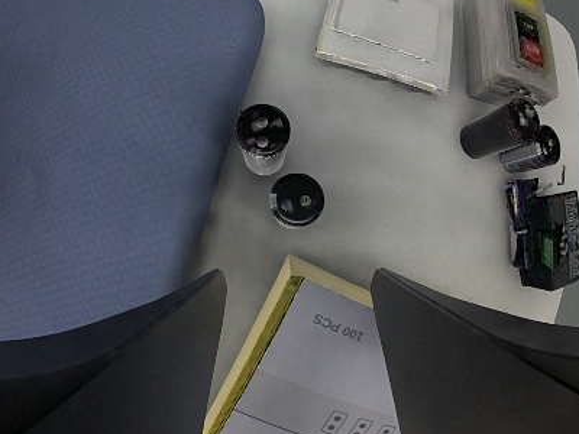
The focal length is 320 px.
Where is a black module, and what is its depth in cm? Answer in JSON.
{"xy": [552, 268], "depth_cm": 16.1}
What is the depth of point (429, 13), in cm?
19.4
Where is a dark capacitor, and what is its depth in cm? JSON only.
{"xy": [290, 209], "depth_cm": 15.5}
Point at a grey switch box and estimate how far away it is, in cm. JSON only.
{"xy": [489, 42], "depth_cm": 17.7}
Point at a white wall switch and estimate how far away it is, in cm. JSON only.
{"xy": [372, 3], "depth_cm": 19.4}
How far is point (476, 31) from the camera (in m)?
0.197
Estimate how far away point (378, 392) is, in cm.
12.3
